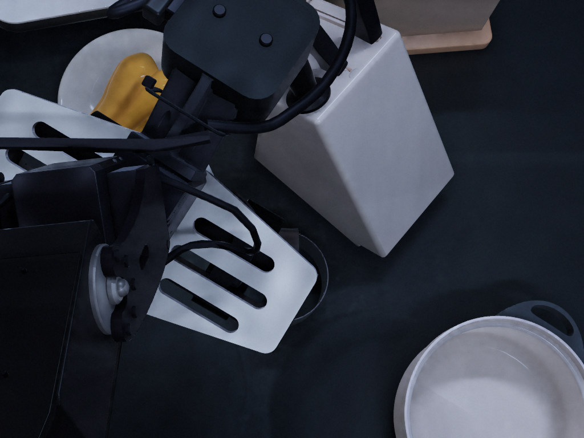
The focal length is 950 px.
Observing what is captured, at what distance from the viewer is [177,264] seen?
0.39m

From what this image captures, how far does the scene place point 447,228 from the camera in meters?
0.62

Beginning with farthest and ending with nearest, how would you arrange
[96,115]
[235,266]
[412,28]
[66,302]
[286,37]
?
[412,28] > [96,115] > [235,266] > [286,37] > [66,302]

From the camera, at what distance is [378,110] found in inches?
20.33

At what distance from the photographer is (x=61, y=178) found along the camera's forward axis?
30.6cm

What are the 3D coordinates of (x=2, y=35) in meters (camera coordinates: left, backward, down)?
(0.190, -0.624, -0.120)

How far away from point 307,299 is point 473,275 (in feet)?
0.36

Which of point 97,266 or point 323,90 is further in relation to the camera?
point 323,90

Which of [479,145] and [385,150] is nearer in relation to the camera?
[385,150]

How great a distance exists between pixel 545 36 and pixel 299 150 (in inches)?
8.91

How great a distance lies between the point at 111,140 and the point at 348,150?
198 millimetres

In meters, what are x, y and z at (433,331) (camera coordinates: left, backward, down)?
(-0.090, -0.603, 0.071)

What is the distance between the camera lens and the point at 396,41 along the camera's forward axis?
502 mm

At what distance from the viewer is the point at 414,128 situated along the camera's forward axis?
54.8 centimetres

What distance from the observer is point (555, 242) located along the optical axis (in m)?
0.62

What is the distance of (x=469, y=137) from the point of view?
2.084ft

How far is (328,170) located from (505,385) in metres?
0.19

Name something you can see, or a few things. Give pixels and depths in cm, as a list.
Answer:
- cookie cutter [298, 242]: 54.1 cm
- white box [363, 155]: 52.5 cm
